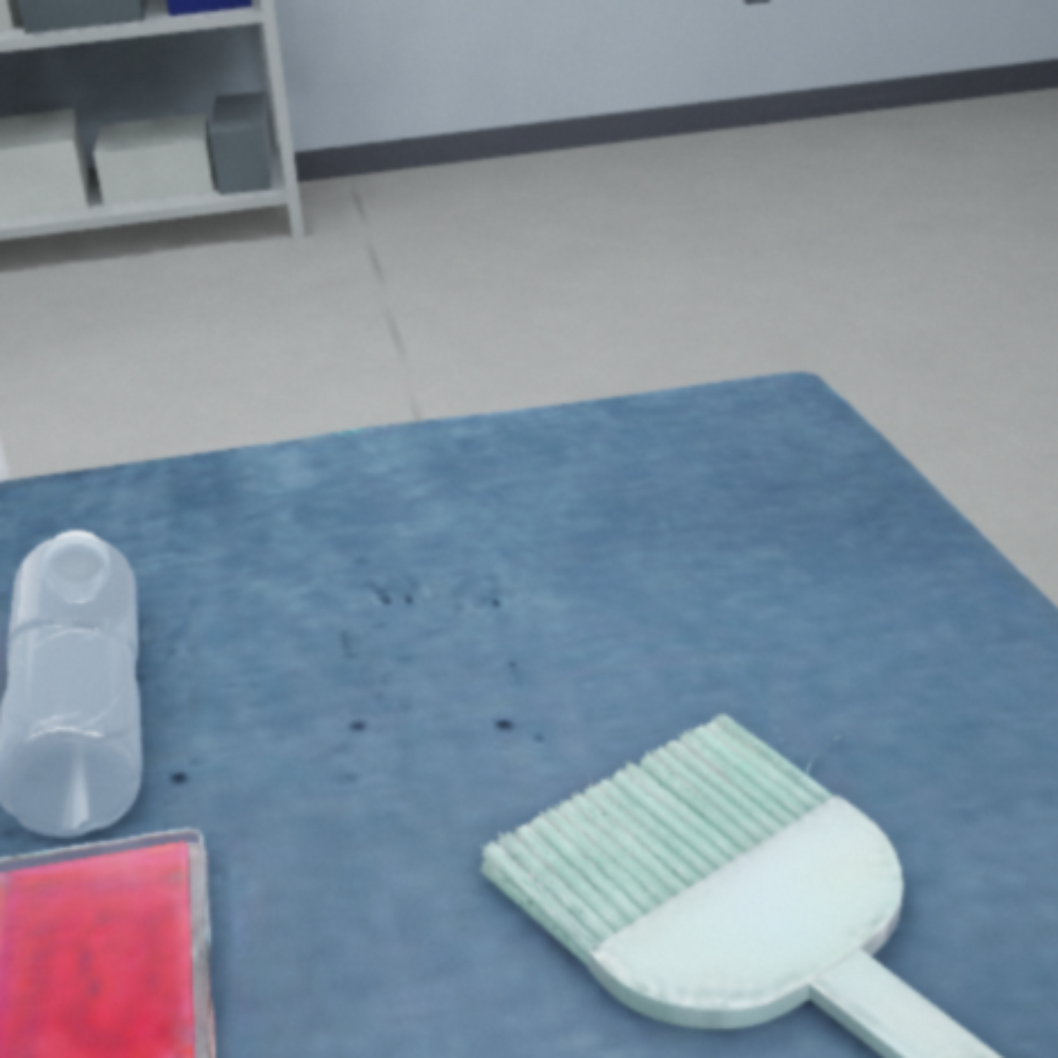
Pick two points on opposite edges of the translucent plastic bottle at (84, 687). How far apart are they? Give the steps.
Real size ~ 5.2 cm
Edge pixels: (7, 679), (137, 693)
Size in pixels = sqrt((137 - 7)**2 + (693 - 679)**2) = 131 px
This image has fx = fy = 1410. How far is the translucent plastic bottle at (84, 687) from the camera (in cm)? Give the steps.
Distance from the camera = focal length * real size / size in pixels = 1410 * 5.2 / 131 = 56.0 cm
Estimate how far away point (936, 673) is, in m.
0.598
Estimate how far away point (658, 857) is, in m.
0.504
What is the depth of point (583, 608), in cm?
66.1
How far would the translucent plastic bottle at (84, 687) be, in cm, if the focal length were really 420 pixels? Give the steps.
Distance from the camera = focal length * real size / size in pixels = 420 * 5.2 / 131 = 16.7 cm
